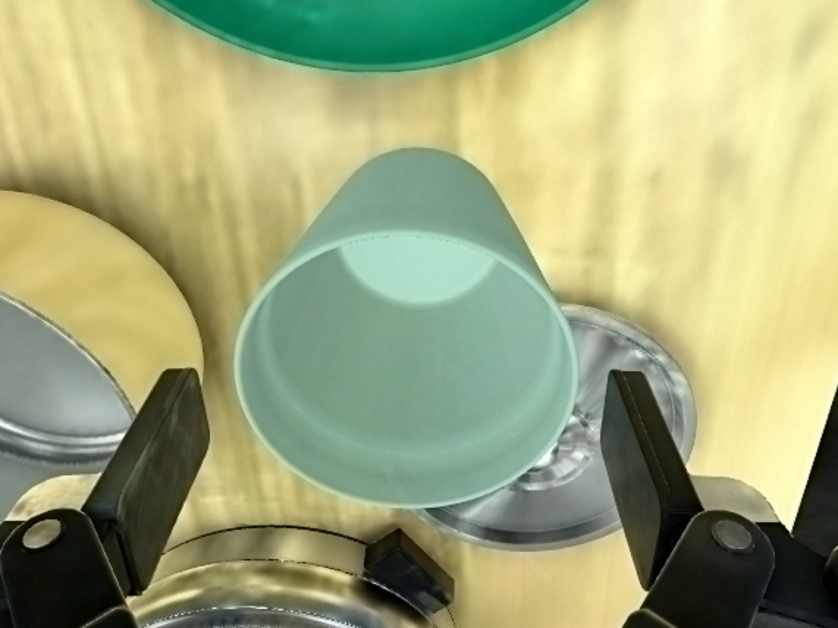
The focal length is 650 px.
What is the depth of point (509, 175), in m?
0.207
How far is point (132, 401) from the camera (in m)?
0.179
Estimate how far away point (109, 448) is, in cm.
25.3
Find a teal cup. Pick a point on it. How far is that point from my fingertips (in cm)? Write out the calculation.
Where the fingertips would meet: pixel (406, 368), depth ≈ 15.1 cm
Teal cup: pixel (458, 405), depth ≈ 18.2 cm
Ahead = object depth − fingertip depth = 18.2 − 15.1 = 3.1 cm
Right of the fingertips ≈ 1.3 cm
Down from the fingertips ≈ 1.6 cm
Distance = √(ahead² + right² + down²) = √(3.1² + 1.3² + 1.6²) = 3.7 cm
